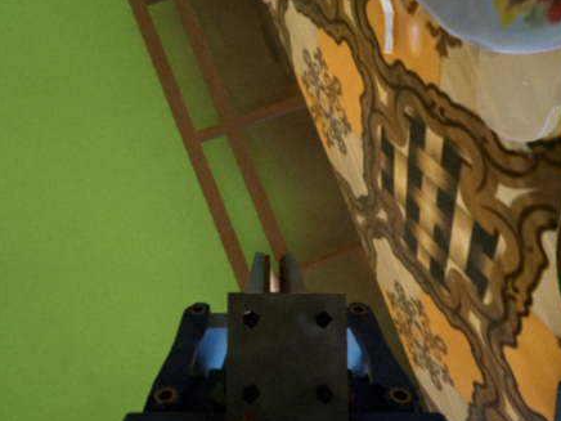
### Which is nearer in depth, the spot at pixel (313, 322) or the spot at pixel (183, 408)? Reply in plain English.
Of the spot at pixel (313, 322) and the spot at pixel (183, 408), the camera is closer to the spot at pixel (313, 322).

### From the camera's point of view, is the spot at pixel (185, 335) or the spot at pixel (247, 346) farther away? Reply in plain English.
Between the spot at pixel (247, 346) and the spot at pixel (185, 335), the one lying at greater depth is the spot at pixel (185, 335).

### the depth at the spot at pixel (232, 420), in inches? Reply in plain English.
By my estimate, the spot at pixel (232, 420) is 4 inches from the camera.

### What distance is the spot at pixel (444, 419) from the camera at, in inches? Reply in plain English.
The spot at pixel (444, 419) appears at a camera distance of 4 inches.

### Depth of the spot at pixel (407, 420) from the viewer, in inches? Reply in plain English.
In this image, the depth of the spot at pixel (407, 420) is roughly 4 inches.

### distance the spot at pixel (247, 346) and the spot at pixel (407, 420)
I need it in inches. Reply in plain English.
The straight-line distance between the spot at pixel (247, 346) and the spot at pixel (407, 420) is 2 inches.

